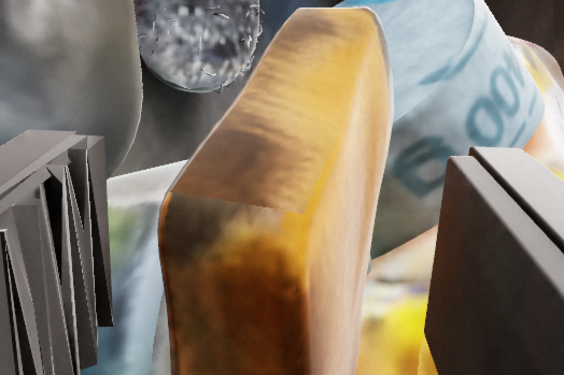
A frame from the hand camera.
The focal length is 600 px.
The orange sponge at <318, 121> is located 1 inch from the end effector's fingertips.
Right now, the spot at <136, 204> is 2 inches from the gripper tips.
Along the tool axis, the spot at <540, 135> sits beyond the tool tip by 5 inches.
